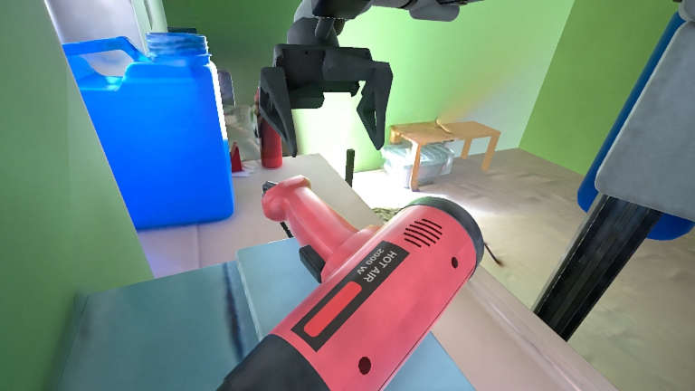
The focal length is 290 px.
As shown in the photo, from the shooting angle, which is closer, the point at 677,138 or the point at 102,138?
the point at 677,138

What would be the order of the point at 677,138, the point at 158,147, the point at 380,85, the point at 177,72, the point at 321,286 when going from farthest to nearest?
the point at 158,147 > the point at 177,72 > the point at 677,138 > the point at 380,85 > the point at 321,286

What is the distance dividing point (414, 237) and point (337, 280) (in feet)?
0.186

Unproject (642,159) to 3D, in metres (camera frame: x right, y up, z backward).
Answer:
(0.493, 0.060, -0.488)

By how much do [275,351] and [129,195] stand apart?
0.683m

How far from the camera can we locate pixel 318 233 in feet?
0.747

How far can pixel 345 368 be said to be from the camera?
0.416 feet

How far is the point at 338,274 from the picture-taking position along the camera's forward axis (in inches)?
6.58

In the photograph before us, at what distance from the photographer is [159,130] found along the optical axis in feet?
1.945

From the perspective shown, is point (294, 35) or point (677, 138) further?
point (677, 138)

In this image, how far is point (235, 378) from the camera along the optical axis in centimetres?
12.2

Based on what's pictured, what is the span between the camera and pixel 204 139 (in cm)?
62.6

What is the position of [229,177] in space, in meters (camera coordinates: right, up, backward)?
(-0.294, 0.044, -0.728)

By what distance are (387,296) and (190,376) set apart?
5.28 inches

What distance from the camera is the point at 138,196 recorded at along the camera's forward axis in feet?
2.128

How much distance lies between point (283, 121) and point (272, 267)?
0.133m

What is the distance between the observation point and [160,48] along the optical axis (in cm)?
55.0
